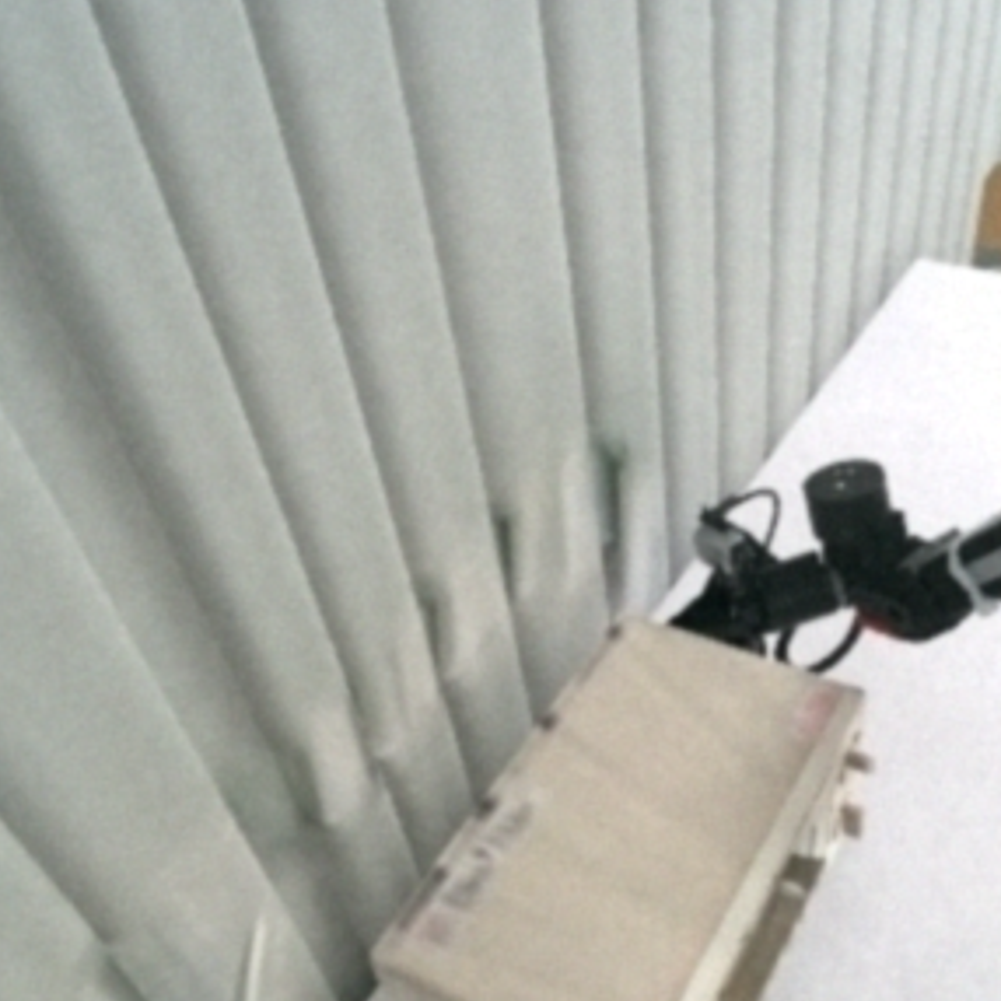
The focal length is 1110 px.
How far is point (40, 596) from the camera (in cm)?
53.3
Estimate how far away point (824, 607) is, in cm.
91.8
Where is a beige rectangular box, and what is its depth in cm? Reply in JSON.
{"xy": [631, 778], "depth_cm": 80.3}
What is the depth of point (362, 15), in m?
0.59
